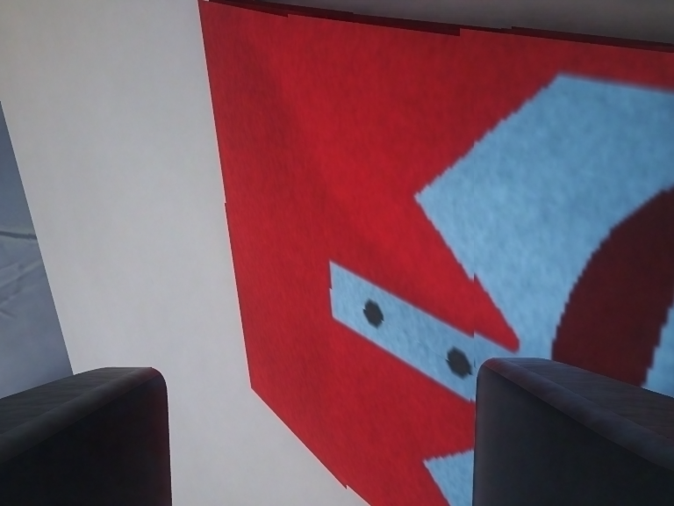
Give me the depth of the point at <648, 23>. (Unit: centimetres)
15.6 centimetres.
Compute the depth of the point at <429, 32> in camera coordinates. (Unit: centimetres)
18.5 centimetres.
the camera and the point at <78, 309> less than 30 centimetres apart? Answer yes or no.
No.
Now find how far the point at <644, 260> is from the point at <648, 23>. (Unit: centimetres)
4.8 centimetres.
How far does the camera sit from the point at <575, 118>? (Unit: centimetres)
15.1 centimetres.
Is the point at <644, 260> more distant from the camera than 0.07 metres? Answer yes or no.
Yes.
